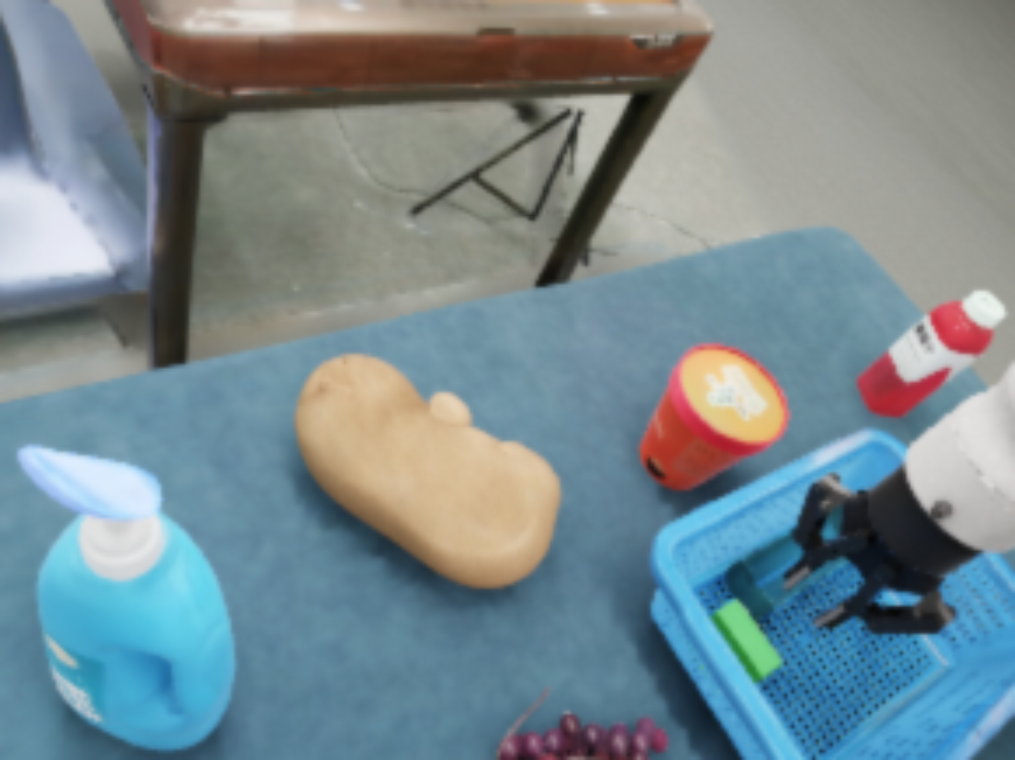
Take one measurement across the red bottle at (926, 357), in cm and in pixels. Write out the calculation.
Actual size ≈ 15.8 cm
Opposite edges: (869, 409), (971, 318)
Size in pixels = √((971 - 869)² + (409 - 318)²) = 137 px
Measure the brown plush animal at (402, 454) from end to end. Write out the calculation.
Actual size ≈ 23.9 cm
Opposite edges: (304, 387), (545, 552)
Size in pixels = √((545 - 304)² + (552 - 387)²) = 292 px
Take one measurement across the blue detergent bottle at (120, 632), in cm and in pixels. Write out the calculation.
Actual size ≈ 9.9 cm
Opposite edges: (42, 636), (230, 627)
Size in pixels = √((230 - 42)² + (636 - 627)²) = 188 px
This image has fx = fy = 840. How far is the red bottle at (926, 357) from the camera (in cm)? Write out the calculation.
Distance = focal length · actual size / size in pixels = 840 · 15.8 / 137 = 96.9 cm
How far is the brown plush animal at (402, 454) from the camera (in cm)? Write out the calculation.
Distance = focal length · actual size / size in pixels = 840 · 23.9 / 292 = 68.8 cm
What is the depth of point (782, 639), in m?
0.783
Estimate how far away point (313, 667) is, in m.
0.634
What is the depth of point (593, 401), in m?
0.884
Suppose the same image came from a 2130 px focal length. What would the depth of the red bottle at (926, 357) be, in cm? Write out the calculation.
Distance = focal length · actual size / size in pixels = 2130 · 15.8 / 137 = 245.6 cm
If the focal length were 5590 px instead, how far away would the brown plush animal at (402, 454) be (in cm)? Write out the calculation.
Distance = focal length · actual size / size in pixels = 5590 · 23.9 / 292 = 457.5 cm
